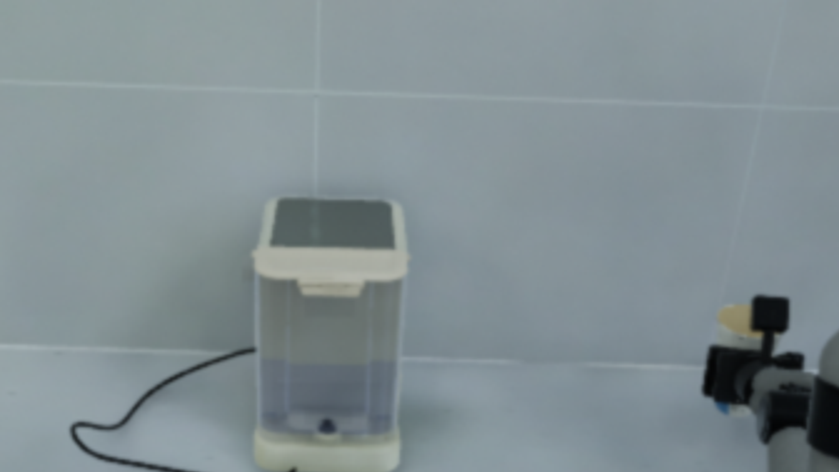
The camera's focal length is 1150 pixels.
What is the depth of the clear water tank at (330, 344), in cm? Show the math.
Real size ~ 24.3 cm
Edges: (330, 247), (330, 437)
Size in the image = 437 - 247 = 190 px
Depth = focal length * real size / size in the image = 1150 * 24.3 / 190 = 147.1 cm
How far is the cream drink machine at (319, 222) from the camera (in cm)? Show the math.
Real size ~ 18.2 cm
Edges: (262, 220), (404, 225)
Size in the image = sqrt((404 - 262)**2 + (225 - 220)**2) = 142 px
Depth = focal length * real size / size in the image = 1150 * 18.2 / 142 = 147.4 cm
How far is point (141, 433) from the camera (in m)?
1.545
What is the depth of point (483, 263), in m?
1.660
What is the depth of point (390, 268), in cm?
136.6
